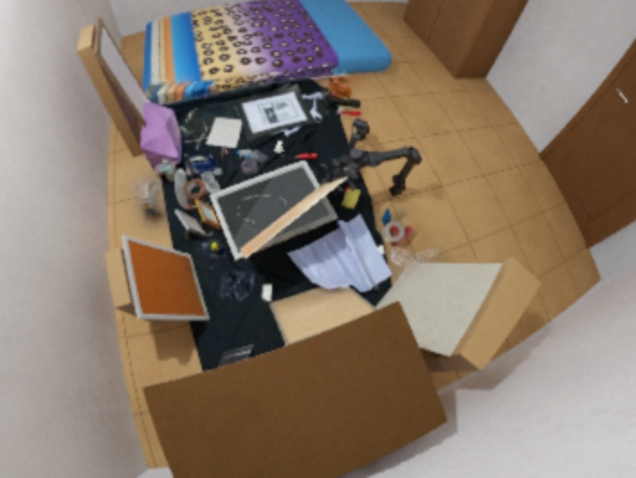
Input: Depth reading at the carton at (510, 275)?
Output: 4 feet
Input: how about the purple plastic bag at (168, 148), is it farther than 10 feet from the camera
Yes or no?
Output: No
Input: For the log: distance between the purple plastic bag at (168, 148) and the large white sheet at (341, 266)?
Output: 4 feet
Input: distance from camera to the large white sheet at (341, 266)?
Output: 6 feet
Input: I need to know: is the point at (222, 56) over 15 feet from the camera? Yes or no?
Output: No
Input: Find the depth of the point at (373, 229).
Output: 6 feet
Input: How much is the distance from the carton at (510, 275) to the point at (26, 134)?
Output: 7 feet
